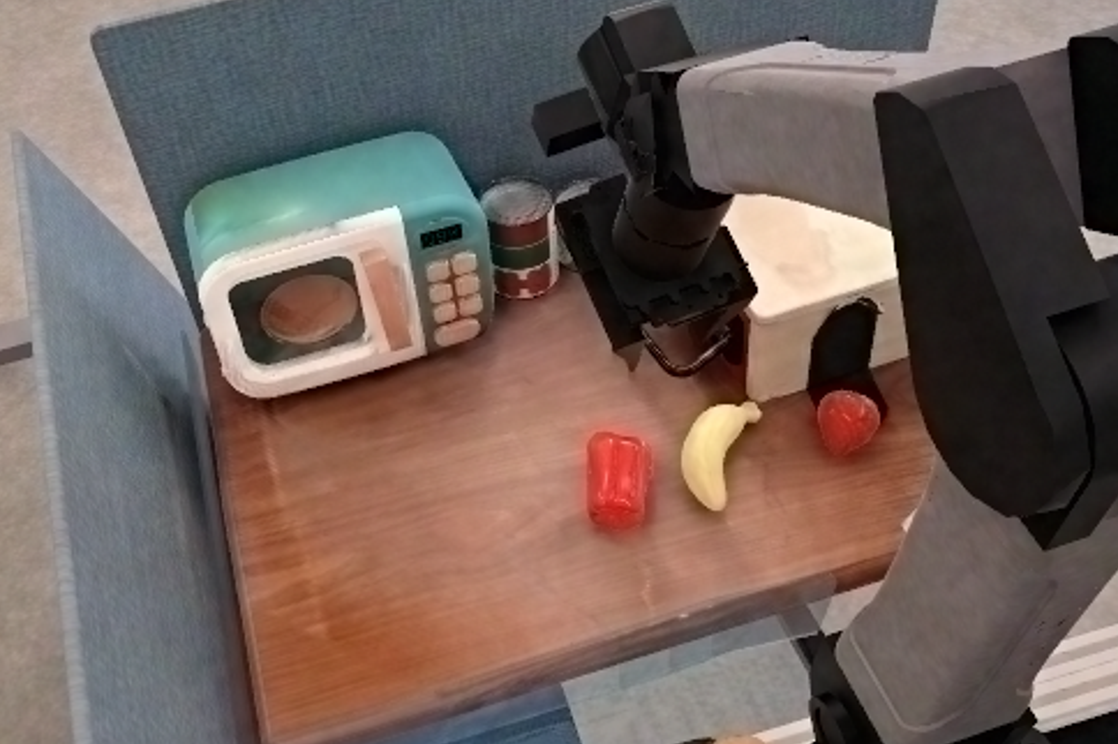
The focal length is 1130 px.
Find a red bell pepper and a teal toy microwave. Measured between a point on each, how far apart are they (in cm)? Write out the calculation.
Red bell pepper: at (624, 474), depth ≈ 75.7 cm
Teal toy microwave: at (303, 259), depth ≈ 81.5 cm
Difference in the image plane ≈ 26.5 cm
Depth difference = 81.5 - 75.7 = 5.8 cm
Total distance = √(difference in the image plane² + depth difference²) = √(26.5² + 5.8²) = 27.1 cm
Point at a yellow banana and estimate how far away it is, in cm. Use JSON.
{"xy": [719, 419], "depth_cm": 79.4}
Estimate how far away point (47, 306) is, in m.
0.821
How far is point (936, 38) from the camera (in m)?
2.317
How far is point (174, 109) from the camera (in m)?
0.844
